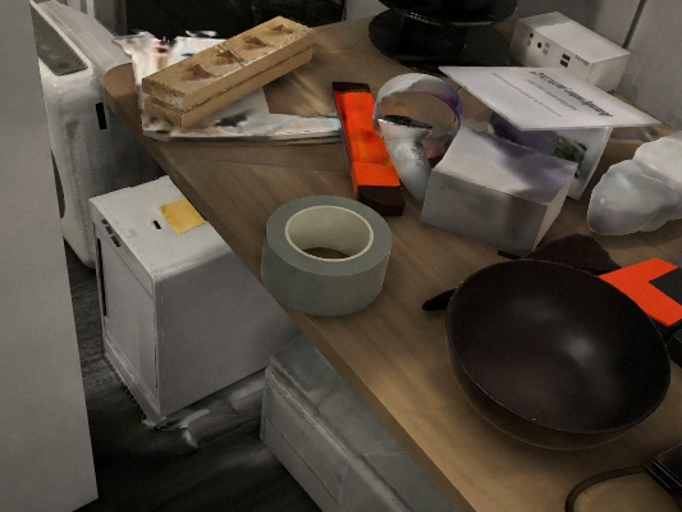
Operator: Which has more distance from the camera: the white plastic bag at (662, 167) or the dark bowl at (552, 357)?
Robot: the white plastic bag
Operator: Measure how far the white plastic bag at (662, 167) and the dark bowl at (552, 357) are from each other. In cm, please.
Robot: 25.8 centimeters
Operator: how far the pale carton at (474, 184) from the point at (439, 48)
In cm, please.
Robot: 37.1 centimeters
Operator: What depth does the camera see the pale carton at (474, 184) at? In cm, please.
Robot: 72.4 centimeters
Operator: Tell me the distance from the viewpoint to the point at (19, 21). In cm, please.
Robot: 43.4 centimeters
Operator: Of the two, the point at (522, 251) and the point at (9, 256), which is closest to the camera?
Robot: the point at (9, 256)
